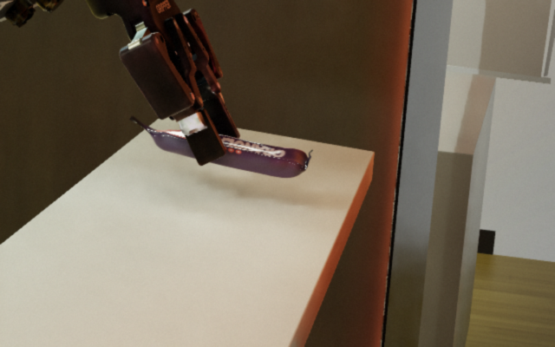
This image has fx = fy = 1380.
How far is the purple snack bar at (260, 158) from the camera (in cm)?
101.0
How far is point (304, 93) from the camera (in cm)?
141.7
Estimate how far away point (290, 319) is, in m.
0.78
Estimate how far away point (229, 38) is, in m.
1.42
